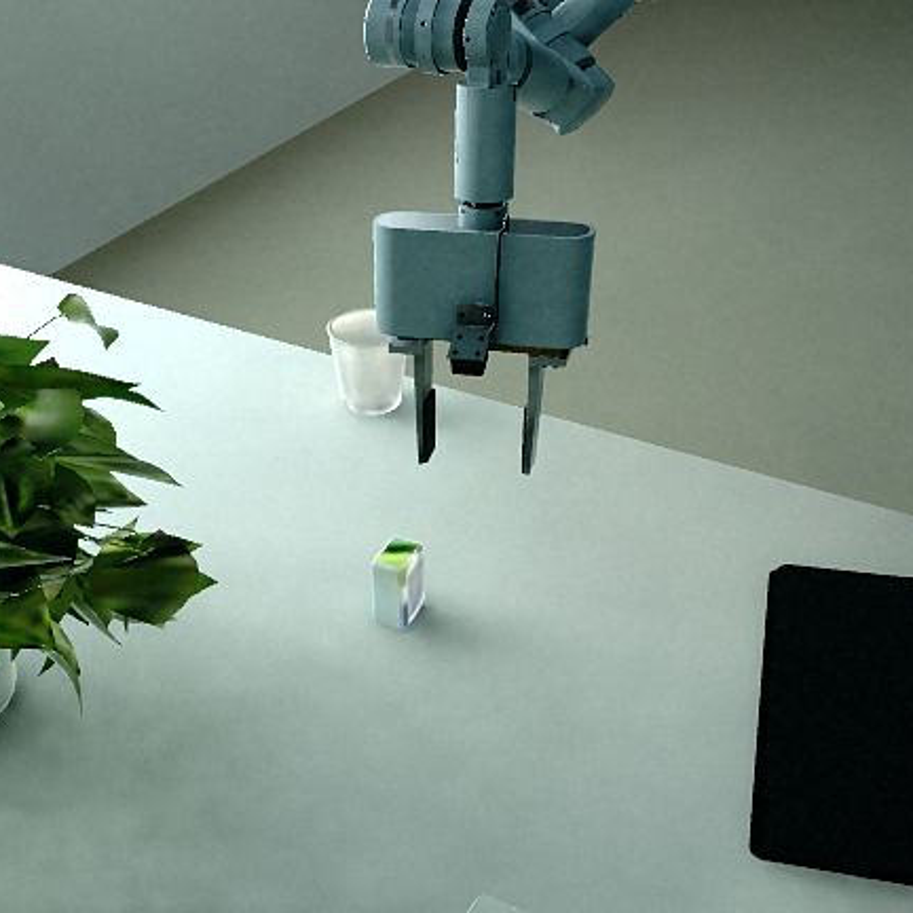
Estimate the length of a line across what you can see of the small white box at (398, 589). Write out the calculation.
Real size ≈ 7.3 cm
Edges: (398, 536), (398, 627)
Size in pixels = 627 - 536 = 91 px
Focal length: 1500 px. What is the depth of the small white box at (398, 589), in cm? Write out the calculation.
Depth = focal length × real size / size in pixels = 1500 × 7.3 / 91 = 120.3 cm
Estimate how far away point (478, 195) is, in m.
1.048
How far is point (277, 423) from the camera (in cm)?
148.6
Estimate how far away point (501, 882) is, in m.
0.983
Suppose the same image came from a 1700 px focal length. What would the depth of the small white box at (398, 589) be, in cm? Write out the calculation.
Depth = focal length × real size / size in pixels = 1700 × 7.3 / 91 = 136.4 cm
